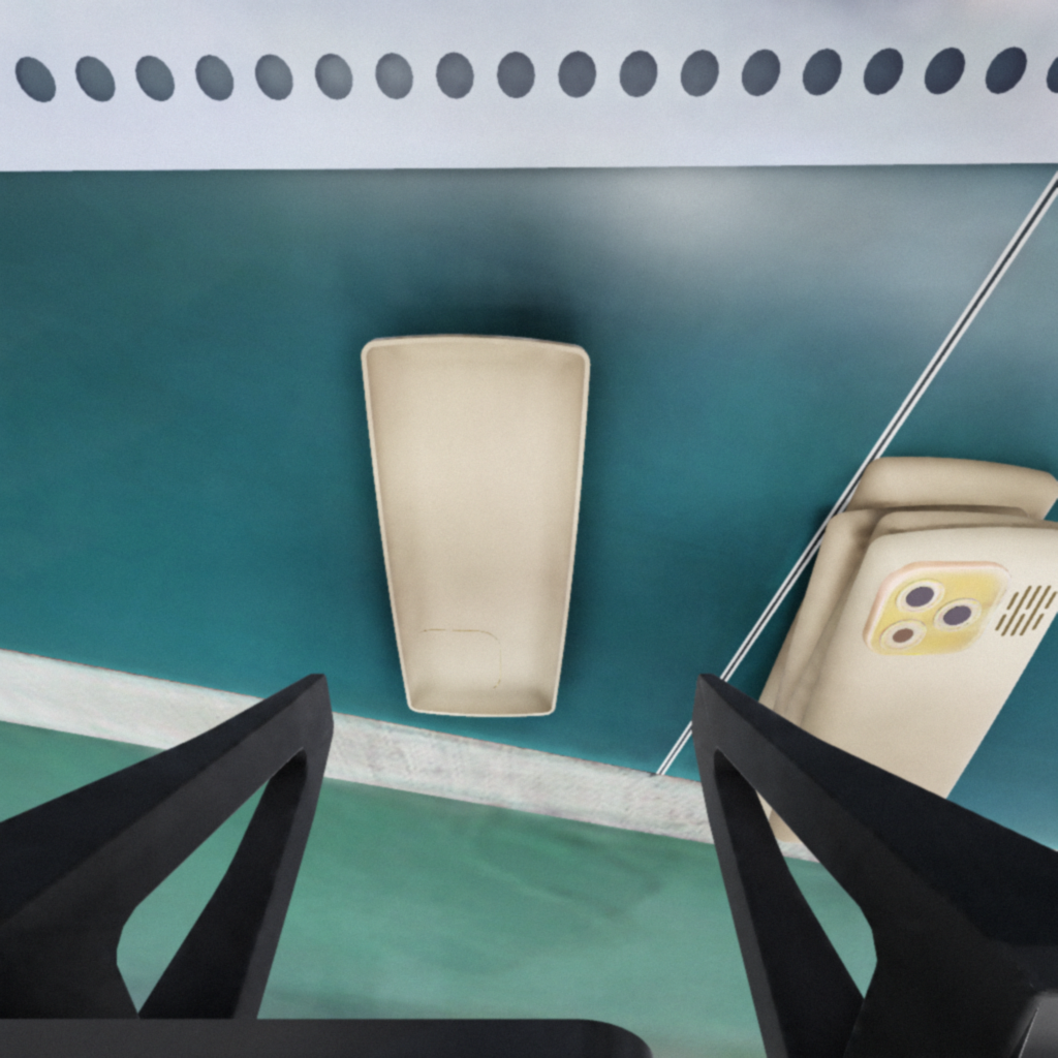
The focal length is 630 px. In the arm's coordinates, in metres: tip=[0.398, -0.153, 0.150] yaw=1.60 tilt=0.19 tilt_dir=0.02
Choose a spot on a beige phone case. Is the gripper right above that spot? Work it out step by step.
Beige phone case: at (499, 610)
Going straight down, the gripper lands at: (518, 505)
Gap right in the image ≈ -0.006 m
Gap up in the image ≈ -0.041 m
Image right, in the arm's axes = (cos(yaw), sin(yaw)) = (cos(1.60), sin(1.60)) = (-0.029, 1.000)
Image up, in the arm's axes = (-sin(yaw), cos(yaw)) = (-1.000, -0.029)
Move = gap right * image right + gap up * image up = -0.006 * (-0.029, 1.000) + (-0.041) * (-1.000, -0.029) = (0.041, -0.005) m
Target = tip + move = (0.398, -0.153) + (0.041, -0.005) = (0.439, -0.158) m
Distance to move = sqrt(0.041^2 + (-0.005)^2) = 0.041 m
Lined up (within 0.02 m)? 0.041 >= 0.02, so no
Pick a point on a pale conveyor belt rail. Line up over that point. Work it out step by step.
Pale conveyor belt rail: at (561, 781)
Going straight down, the gripper lands at: (518, 505)
Gap right in the image ≈ 0.017 m
Gap up in the image ≈ -0.139 m
Image right, in the arm's axes = (cos(yaw), sin(yaw)) = (cos(1.60), sin(1.60)) = (-0.029, 1.000)
Image up, in the arm's axes = (-sin(yaw), cos(yaw)) = (-1.000, -0.029)
Move = gap right * image right + gap up * image up = 0.017 * (-0.029, 1.000) + (-0.139) * (-1.000, -0.029) = (0.139, 0.021) m
Target = tip + move = (0.398, -0.153) + (0.139, 0.021) = (0.537, -0.132) m
Distance to move = sqrt(0.139^2 + 0.021^2) = 0.141 m
Lined up already (within 0.02 m)? 0.141 >= 0.02, so no
